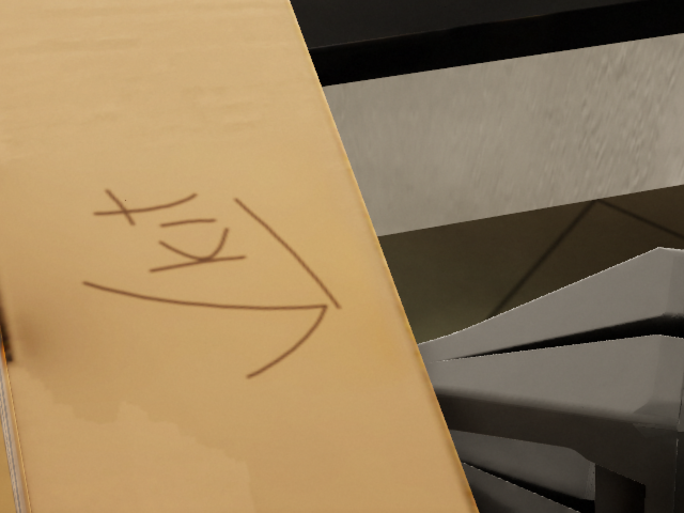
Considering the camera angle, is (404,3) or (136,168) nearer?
(136,168)

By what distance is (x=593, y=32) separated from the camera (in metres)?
1.031

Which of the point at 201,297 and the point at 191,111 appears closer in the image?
the point at 201,297

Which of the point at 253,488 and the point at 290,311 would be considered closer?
the point at 253,488

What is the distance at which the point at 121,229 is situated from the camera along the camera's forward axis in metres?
0.401

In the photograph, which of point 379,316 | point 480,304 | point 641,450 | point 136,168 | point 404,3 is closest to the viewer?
point 641,450

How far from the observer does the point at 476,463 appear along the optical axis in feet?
1.298

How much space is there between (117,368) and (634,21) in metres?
0.701

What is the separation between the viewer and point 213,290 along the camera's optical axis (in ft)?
1.278

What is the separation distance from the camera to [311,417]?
0.365 m

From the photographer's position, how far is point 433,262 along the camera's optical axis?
1760 millimetres

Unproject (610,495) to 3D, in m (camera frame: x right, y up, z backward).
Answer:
(0.049, -0.043, -0.373)

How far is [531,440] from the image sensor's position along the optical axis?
14.34 inches

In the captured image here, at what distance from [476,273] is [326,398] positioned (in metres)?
1.388

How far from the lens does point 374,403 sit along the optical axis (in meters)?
0.368

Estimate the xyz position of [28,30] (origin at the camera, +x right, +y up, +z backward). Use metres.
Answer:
(-0.068, 0.049, -0.447)

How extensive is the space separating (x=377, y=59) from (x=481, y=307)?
2.411ft

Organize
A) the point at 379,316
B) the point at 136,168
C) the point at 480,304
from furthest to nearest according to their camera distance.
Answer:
1. the point at 480,304
2. the point at 136,168
3. the point at 379,316

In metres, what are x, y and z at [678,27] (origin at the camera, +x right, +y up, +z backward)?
(0.170, 0.116, -1.044)

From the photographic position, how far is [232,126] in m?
0.428

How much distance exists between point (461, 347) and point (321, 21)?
2.115 feet

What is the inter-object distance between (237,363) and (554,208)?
145.4cm

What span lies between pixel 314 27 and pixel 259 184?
0.598m
